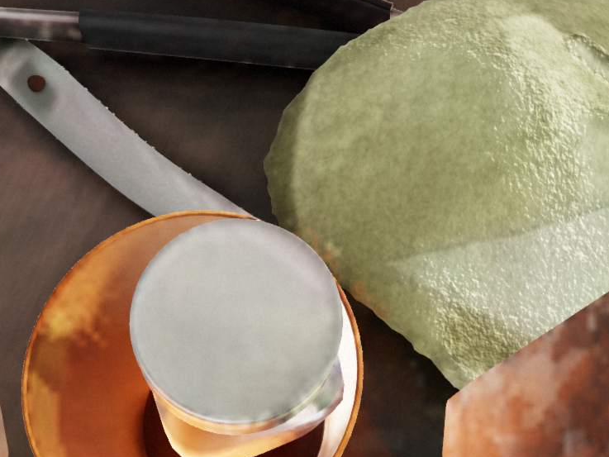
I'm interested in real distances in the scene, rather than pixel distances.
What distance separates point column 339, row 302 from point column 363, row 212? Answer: Approximately 7.2 cm.
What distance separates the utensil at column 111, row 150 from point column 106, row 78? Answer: Approximately 3.7 cm.
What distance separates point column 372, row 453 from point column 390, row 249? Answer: Approximately 7.1 cm.
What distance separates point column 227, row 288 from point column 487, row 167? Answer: Approximately 9.3 cm.
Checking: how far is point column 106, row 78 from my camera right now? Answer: Maybe 30.0 cm.
